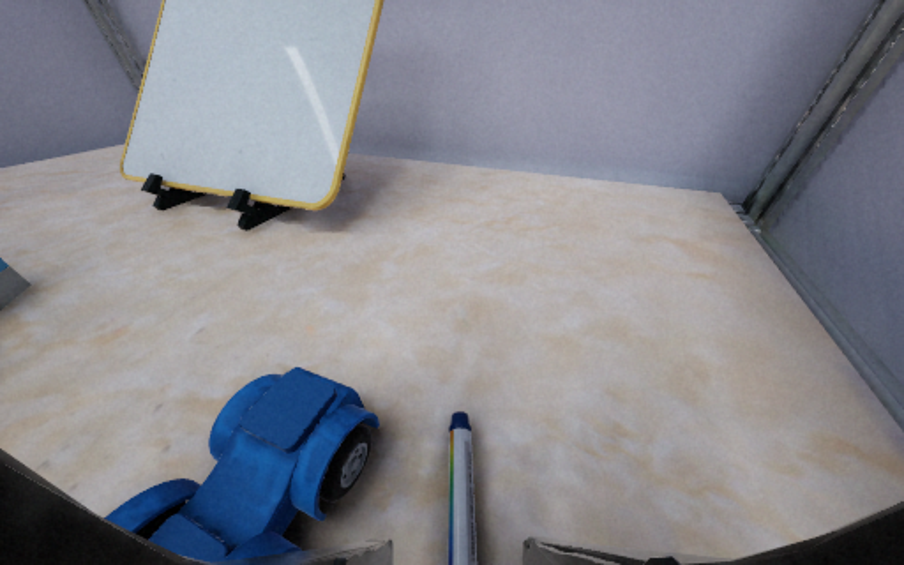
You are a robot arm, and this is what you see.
Straight-line range from the fingertips to the black holder @ (260,212): 0.346 metres.
Straight-line range from the fingertips to the white marker: 0.052 metres.
Straight-line range from the fingertips to the spot at pixel (542,376): 0.101 metres.
